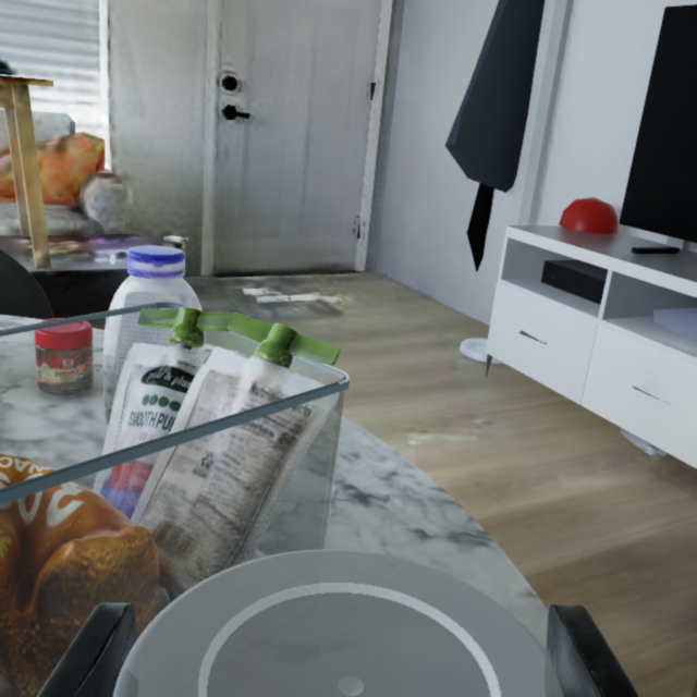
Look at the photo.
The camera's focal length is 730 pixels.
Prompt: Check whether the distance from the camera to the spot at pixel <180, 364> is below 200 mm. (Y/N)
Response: N.

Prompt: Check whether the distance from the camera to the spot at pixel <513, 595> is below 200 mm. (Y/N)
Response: N.

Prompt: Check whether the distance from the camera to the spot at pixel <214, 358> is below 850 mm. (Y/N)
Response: Y.

